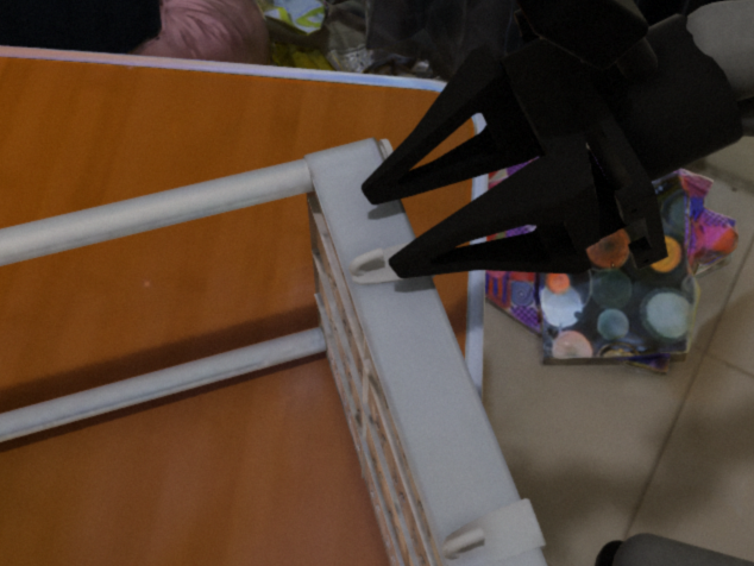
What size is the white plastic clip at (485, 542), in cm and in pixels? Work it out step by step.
Real size ≈ 3.7 cm
Edges: (445, 558), (538, 522)
Size in the image = √((538 - 445)² + (558 - 522)²) = 100 px
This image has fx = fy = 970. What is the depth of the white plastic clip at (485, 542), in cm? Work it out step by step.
Distance from the camera = focal length · real size / size in the image = 970 · 3.7 / 100 = 35.9 cm
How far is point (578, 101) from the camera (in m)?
0.363
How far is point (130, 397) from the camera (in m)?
0.554
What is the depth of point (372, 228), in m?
0.424
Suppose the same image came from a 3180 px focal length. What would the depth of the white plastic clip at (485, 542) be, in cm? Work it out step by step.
Distance from the camera = focal length · real size / size in the image = 3180 · 3.7 / 100 = 117.7 cm
